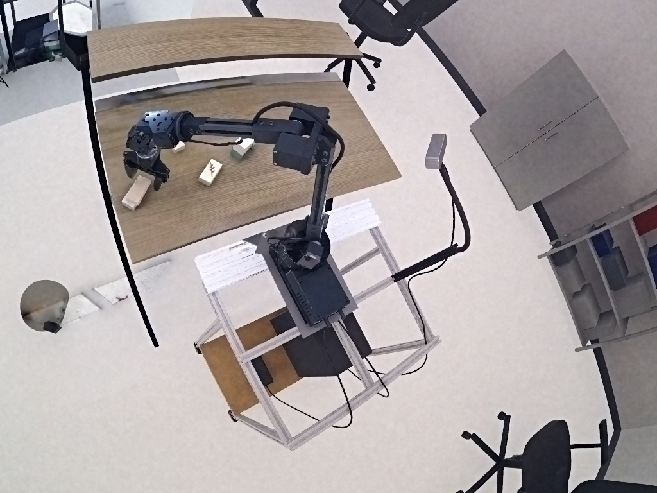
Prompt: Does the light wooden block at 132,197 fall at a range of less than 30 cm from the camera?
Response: no

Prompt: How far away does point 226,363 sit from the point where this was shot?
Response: I'd say 111.4 cm.

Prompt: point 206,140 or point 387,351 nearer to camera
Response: The closer one is point 206,140.

